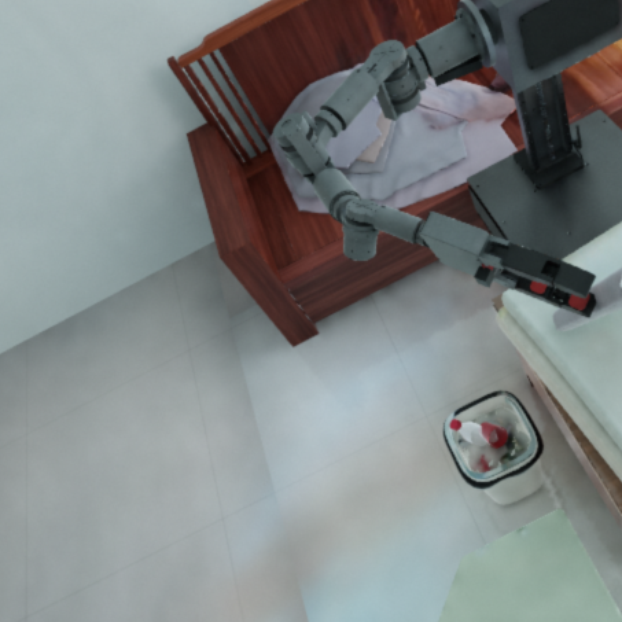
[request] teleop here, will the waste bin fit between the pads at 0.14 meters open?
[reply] Nope.
